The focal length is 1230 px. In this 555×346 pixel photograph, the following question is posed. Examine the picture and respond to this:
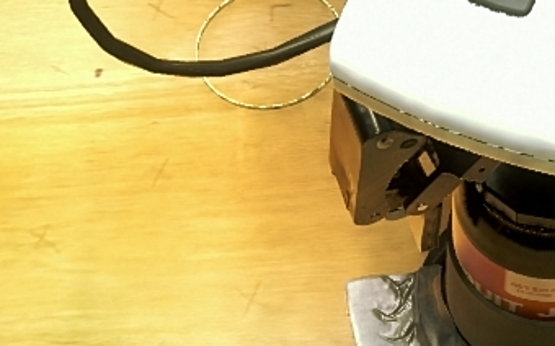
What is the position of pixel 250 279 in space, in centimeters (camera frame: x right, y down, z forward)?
(-1.3, 5.0, 57.9)

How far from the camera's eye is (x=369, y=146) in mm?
383

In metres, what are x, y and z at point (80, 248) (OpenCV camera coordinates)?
(-0.096, 0.037, 0.599)

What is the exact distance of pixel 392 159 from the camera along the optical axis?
1.294 ft

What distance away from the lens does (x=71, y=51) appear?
0.662m

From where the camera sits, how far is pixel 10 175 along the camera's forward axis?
627 millimetres

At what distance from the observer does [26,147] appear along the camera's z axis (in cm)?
63.4

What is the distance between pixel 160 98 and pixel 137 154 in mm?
35

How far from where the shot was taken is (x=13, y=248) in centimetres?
60.4

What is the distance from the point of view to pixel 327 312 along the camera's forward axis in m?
0.566

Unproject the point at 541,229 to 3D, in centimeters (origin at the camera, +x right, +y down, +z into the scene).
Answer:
(9.2, 2.0, 43.3)

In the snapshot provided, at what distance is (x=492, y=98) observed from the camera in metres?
0.278

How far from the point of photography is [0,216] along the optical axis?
61.5 centimetres
